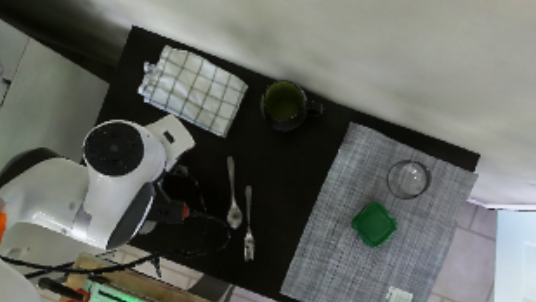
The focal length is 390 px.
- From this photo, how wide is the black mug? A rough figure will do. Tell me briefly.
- Approximately 11 cm.
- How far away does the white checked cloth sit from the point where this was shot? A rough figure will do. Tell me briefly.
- Its depth is about 92 cm.
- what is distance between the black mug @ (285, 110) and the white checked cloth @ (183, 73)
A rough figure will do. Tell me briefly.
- Around 26 cm, point to point.
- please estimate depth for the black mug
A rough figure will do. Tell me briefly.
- The black mug sits about 93 cm away.
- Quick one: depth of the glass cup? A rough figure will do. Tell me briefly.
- Its depth is about 92 cm.
